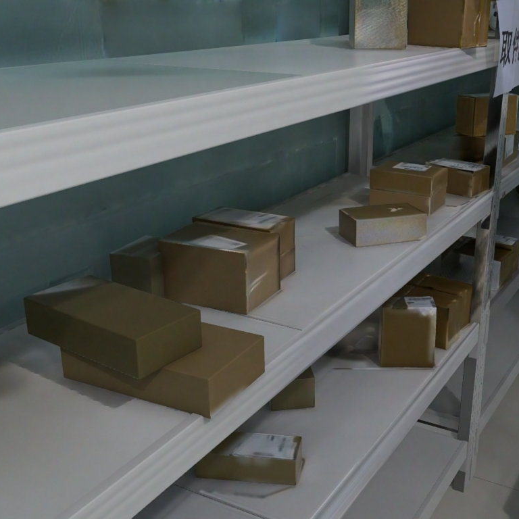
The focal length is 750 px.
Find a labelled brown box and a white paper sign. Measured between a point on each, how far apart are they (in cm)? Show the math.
Labelled brown box: at (415, 342), depth ≈ 172.3 cm
White paper sign: at (509, 10), depth ≈ 167.9 cm
Offset across the image ≈ 77.3 cm
Depth offset = 172.3 - 167.9 = 4.4 cm
Total distance = √(offset across the image² + depth offset²) = √(77.3² + 4.4²) = 77.4 cm
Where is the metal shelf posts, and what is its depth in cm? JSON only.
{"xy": [488, 242], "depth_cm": 189.6}
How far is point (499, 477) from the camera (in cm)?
222.7
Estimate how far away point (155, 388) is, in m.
0.881
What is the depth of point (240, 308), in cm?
113.4
